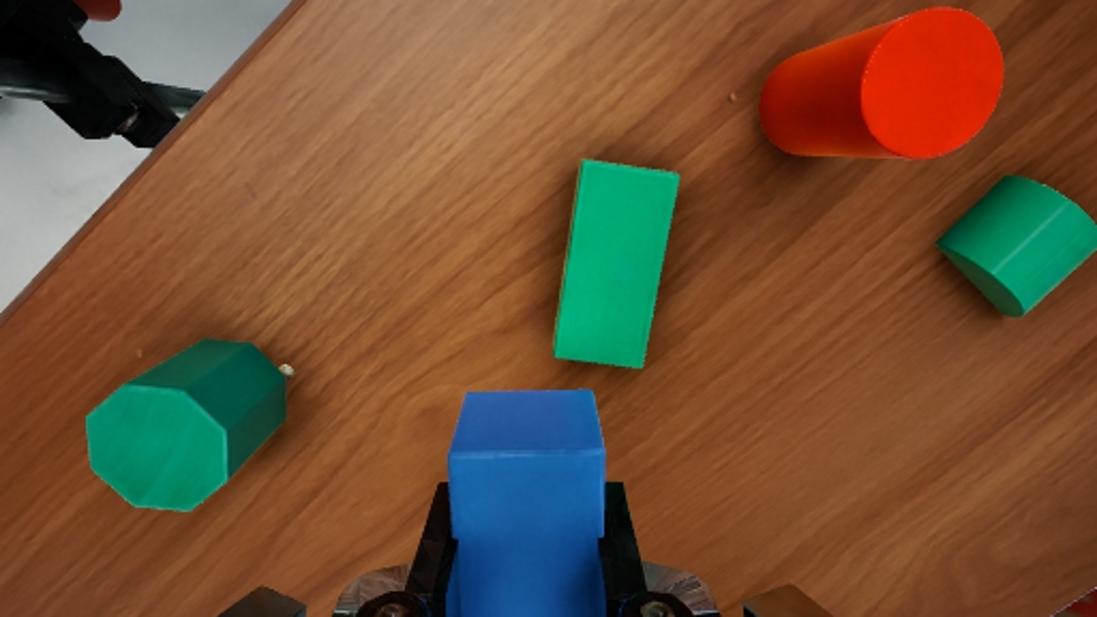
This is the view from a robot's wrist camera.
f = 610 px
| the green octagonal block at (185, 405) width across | 37 mm |
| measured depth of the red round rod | 126 mm |
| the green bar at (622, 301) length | 61 mm |
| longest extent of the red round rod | 62 mm |
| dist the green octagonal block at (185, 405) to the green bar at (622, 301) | 125 mm |
